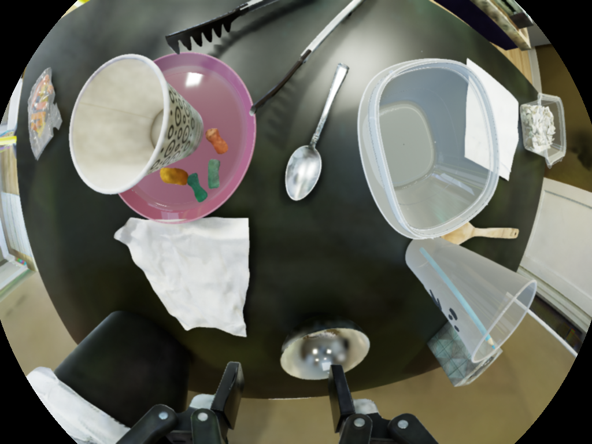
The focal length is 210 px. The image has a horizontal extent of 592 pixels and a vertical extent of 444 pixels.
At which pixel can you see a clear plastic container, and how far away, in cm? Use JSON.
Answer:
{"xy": [527, 147], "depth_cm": 22.8}

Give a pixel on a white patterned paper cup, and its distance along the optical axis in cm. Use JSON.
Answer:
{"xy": [151, 129], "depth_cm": 17.6}

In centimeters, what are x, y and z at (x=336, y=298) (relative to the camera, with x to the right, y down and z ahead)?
(5.6, 10.7, 28.5)

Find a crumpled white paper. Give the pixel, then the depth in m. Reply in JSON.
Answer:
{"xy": [196, 268], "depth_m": 0.239}

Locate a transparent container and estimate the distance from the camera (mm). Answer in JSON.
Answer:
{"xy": [405, 182], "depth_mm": 239}

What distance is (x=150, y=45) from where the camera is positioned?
151mm

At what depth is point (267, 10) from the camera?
157 millimetres

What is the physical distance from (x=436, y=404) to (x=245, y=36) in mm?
821

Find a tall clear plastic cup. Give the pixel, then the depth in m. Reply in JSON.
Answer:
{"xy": [498, 307], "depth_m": 0.107}

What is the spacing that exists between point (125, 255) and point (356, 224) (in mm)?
316

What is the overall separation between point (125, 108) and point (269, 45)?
157 millimetres

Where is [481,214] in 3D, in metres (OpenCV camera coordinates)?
(0.318, -0.012, 0.272)

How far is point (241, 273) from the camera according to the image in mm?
238

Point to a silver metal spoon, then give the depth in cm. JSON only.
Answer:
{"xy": [298, 188], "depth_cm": 21.9}

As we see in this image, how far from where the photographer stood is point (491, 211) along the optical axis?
0.274 meters

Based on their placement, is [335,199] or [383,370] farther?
[383,370]

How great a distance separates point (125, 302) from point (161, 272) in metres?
0.122

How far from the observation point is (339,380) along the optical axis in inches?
3.51

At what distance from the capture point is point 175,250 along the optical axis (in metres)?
0.225

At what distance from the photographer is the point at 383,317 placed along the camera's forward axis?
31.3 centimetres

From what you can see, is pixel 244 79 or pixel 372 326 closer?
pixel 244 79

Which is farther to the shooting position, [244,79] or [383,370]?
[383,370]

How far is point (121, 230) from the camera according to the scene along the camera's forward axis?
0.202 m
